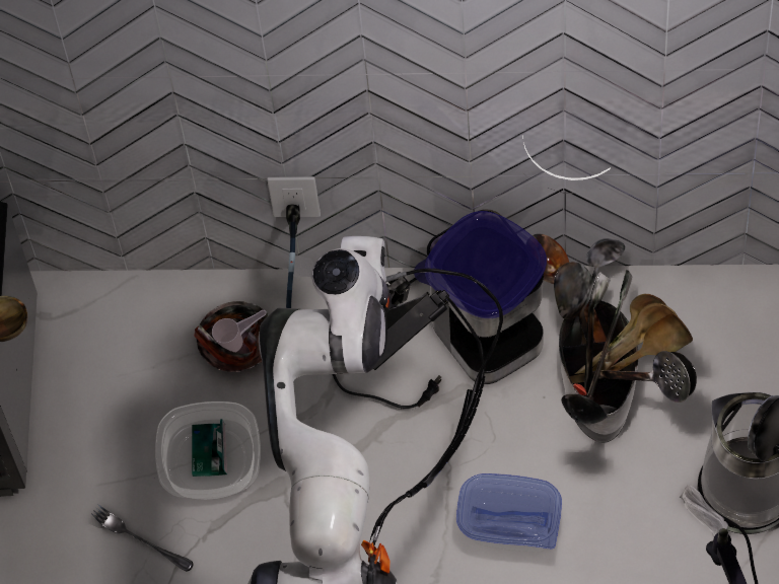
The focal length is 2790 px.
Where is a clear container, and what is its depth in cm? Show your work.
Location: (242, 464)
Endpoints: (155, 450), (260, 450)
Apparent size = 260 - 155 = 105 px
Physical size ~ 17.2 cm
Distance = focal length * physical size / apparent size = 2790 * 17.2 / 105 = 457.0 cm
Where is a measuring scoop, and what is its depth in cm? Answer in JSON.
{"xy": [222, 333], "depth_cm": 467.2}
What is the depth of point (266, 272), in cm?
474.0
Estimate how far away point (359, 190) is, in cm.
450.7
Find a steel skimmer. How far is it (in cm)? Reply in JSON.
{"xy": [667, 387], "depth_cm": 437.2}
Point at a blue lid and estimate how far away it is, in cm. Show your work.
Location: (527, 503)
Endpoints: (457, 503), (560, 515)
Apparent size = sqrt((560 - 457)**2 + (515 - 503)**2) = 104 px
Physical size ~ 16.4 cm
Distance = focal length * physical size / apparent size = 2790 * 16.4 / 104 = 440.0 cm
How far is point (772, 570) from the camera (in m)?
4.425
